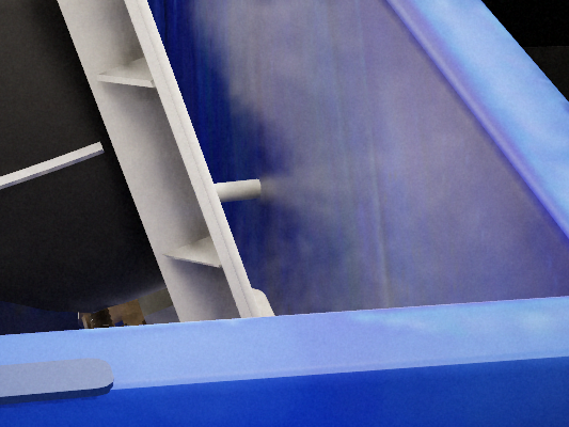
How far is the point at (x=209, y=232) to the point at (x=62, y=263) (mm)? Leave out the unit. 37
Okay, the point at (x=59, y=207) versus the point at (x=310, y=76): which one's closer to the camera? point at (x=59, y=207)
Is it the case that the point at (x=390, y=19) is closer to the camera than the point at (x=280, y=369)? No.
What's the spatial distance between the point at (x=310, y=76) and the point at (x=63, y=291) (mm)? Leave out the unit. 103
What distance is there between the point at (x=390, y=19) and the point at (x=59, y=207) (mm)? Leave out the unit. 80
Depth reading at the point at (x=62, y=263) (mm)? Leave out the unit. 500
How far is the point at (x=209, y=232) from where the picture was taken (mm)? Leave out the unit. 479
